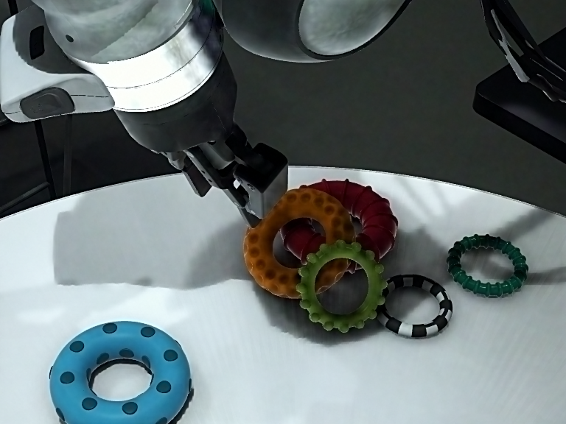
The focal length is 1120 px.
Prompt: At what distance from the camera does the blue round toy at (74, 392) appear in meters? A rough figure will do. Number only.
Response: 0.75

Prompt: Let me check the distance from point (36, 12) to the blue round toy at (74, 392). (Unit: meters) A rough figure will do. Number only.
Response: 0.26

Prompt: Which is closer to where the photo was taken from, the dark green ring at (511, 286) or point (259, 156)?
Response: point (259, 156)

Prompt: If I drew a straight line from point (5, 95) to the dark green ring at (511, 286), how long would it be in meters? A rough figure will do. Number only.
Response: 0.42

